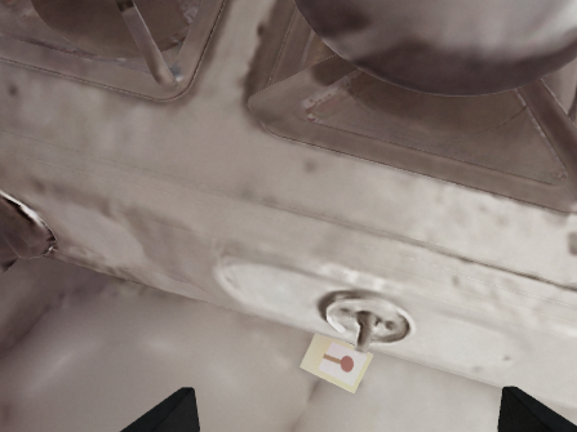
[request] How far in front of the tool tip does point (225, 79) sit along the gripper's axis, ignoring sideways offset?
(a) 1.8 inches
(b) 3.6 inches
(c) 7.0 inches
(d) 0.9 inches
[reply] c
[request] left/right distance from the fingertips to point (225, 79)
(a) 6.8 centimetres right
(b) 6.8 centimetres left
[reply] b
